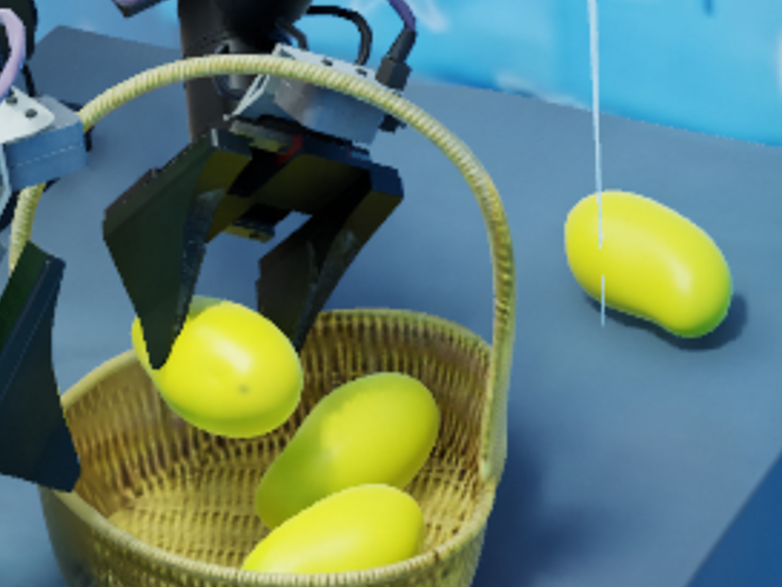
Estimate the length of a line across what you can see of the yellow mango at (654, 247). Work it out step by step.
Real span ≈ 6.2 cm
Edge pixels: (627, 313), (670, 209)
Apparent span = √((670 - 627)² + (313 - 209)²) = 113 px
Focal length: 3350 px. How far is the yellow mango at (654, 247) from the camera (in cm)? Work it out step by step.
Depth = focal length · real span / apparent span = 3350 · 6.2 / 113 = 183.8 cm
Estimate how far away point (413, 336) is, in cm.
176.4
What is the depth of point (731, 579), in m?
1.731
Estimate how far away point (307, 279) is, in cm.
166.8
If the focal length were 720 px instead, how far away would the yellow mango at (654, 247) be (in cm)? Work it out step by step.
Depth = focal length · real span / apparent span = 720 · 6.2 / 113 = 39.5 cm
